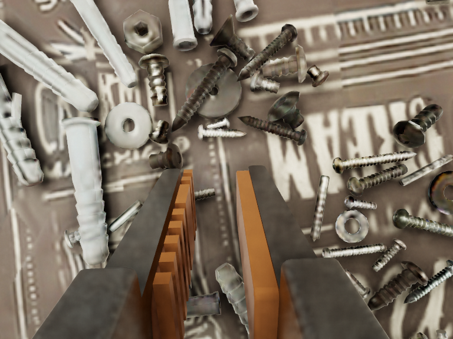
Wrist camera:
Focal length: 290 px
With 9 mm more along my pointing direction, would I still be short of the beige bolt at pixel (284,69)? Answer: yes
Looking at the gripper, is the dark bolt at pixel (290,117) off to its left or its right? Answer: right
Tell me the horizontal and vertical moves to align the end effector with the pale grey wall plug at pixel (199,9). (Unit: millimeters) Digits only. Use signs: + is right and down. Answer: [-4, -44]
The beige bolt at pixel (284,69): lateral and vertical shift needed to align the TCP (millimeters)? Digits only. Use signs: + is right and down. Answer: [19, -29]
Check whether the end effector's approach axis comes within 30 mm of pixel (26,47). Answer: no
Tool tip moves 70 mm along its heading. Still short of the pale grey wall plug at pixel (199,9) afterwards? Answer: no
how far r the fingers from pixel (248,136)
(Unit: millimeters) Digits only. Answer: 23
